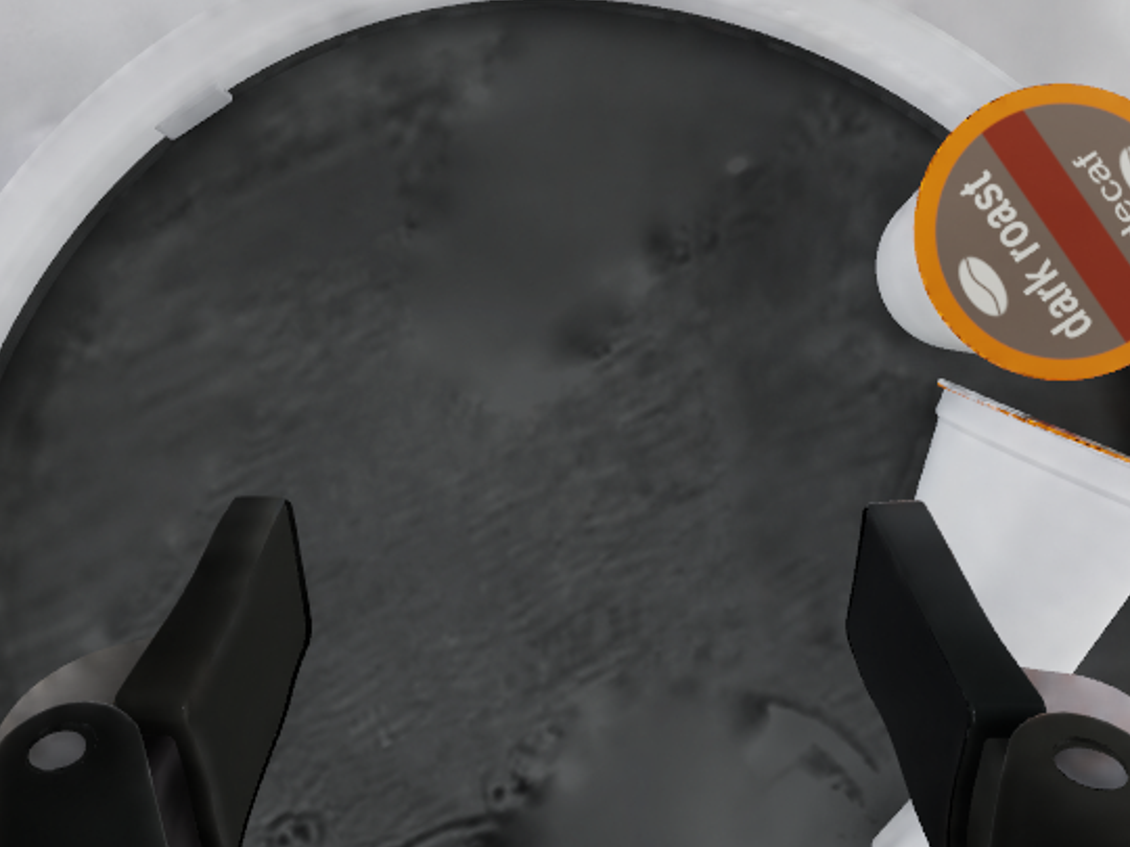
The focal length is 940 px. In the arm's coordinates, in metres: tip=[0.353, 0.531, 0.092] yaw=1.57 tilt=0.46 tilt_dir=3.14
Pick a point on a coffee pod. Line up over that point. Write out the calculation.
Coffee pod: pixel (1026, 264)
Where the gripper would land: (573, 484)
Gap right in the picture ≈ 0.076 m
Gap up in the picture ≈ 0.042 m
Picture right, in the arm's axes = (cos(yaw), sin(yaw)) = (cos(1.57), sin(1.57)) = (0.001, 1.000)
Picture up, in the arm's axes = (-sin(yaw), cos(yaw)) = (-1.000, 0.001)
Move = gap right × picture right + gap up × picture up = 0.076 × (0.001, 1.000) + 0.042 × (-1.000, 0.001) = (-0.042, 0.076) m
New position = tip + move = (0.353, 0.531) + (-0.042, 0.076) = (0.311, 0.607) m
Length of the move = √((-0.042)² + 0.076²) = 0.087 m
Already lined up (within 0.02 m)? 0.087 ≥ 0.02, so no
